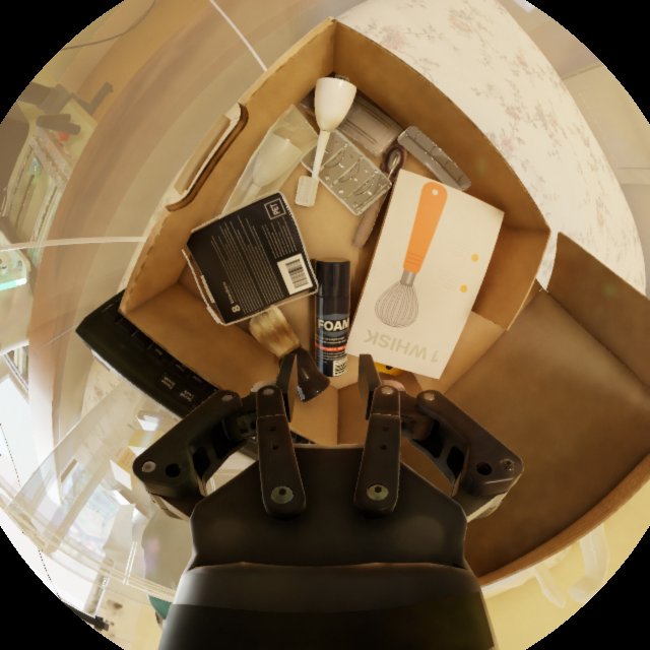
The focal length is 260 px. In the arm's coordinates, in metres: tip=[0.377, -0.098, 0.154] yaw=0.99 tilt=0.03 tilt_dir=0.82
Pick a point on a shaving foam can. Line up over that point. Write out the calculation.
Shaving foam can: at (333, 337)
Going straight down, the gripper lands at: (323, 316)
Error right in the image ≈ 0.010 m
Error up in the image ≈ -0.021 m
Image right, in the arm's axes = (cos(yaw), sin(yaw)) = (cos(0.99), sin(0.99)) = (0.549, 0.836)
Image up, in the arm's axes = (-sin(yaw), cos(yaw)) = (-0.836, 0.549)
Move = error right × image right + error up × image up = 0.010 × (0.549, 0.836) + (-0.021) × (-0.836, 0.549) = (0.023, -0.003) m
New position = tip + move = (0.377, -0.098) + (0.023, -0.003) = (0.400, -0.101) m
Distance to move = √(0.023² + (-0.003)²) = 0.023 m
Lined up to begin with (within 0.02 m)? 0.023 ≥ 0.02, so no
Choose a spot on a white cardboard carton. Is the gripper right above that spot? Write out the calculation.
White cardboard carton: at (430, 252)
Going straight down, the gripper lands at: (323, 316)
Error right in the image ≈ 0.099 m
Error up in the image ≈ 0.065 m
Image right, in the arm's axes = (cos(yaw), sin(yaw)) = (cos(0.99), sin(0.99)) = (0.549, 0.836)
Image up, in the arm's axes = (-sin(yaw), cos(yaw)) = (-0.836, 0.549)
Move = error right × image right + error up × image up = 0.099 × (0.549, 0.836) + 0.065 × (-0.836, 0.549) = (0.000, 0.118) m
New position = tip + move = (0.377, -0.098) + (0.000, 0.118) = (0.377, 0.020) m
Distance to move = √(0.000² + 0.118²) = 0.118 m
Lined up (within 0.02 m)? 0.118 ≥ 0.02, so no
